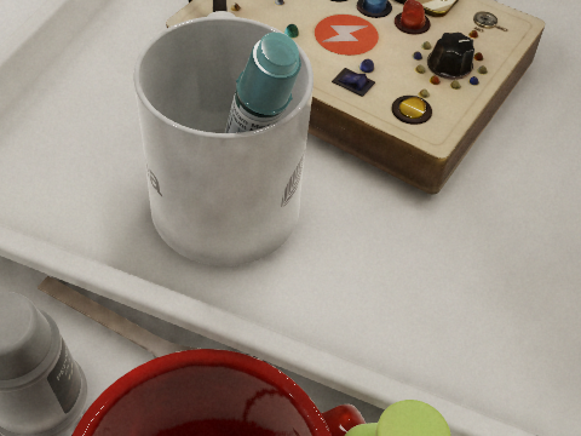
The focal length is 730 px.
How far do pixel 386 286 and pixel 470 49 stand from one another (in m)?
0.152

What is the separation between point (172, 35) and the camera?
1.130 ft

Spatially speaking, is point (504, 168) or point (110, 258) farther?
point (504, 168)

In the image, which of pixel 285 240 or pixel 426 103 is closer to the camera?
pixel 285 240

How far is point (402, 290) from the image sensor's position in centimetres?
37.5

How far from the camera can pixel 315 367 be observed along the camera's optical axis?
1.035ft

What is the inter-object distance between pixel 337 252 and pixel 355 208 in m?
0.032

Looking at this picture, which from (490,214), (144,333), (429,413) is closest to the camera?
(429,413)

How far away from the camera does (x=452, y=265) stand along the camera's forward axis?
0.386m

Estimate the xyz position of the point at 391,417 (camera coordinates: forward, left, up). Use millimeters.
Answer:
(211, -29, -57)

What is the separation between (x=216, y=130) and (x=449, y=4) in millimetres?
180

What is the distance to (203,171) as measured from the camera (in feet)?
1.048

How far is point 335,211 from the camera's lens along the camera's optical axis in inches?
15.90

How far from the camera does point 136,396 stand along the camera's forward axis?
260 millimetres

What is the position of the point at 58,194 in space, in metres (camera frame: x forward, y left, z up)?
(0.400, 0.129, 0.013)

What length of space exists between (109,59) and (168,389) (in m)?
0.272

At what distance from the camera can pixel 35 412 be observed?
0.302 m
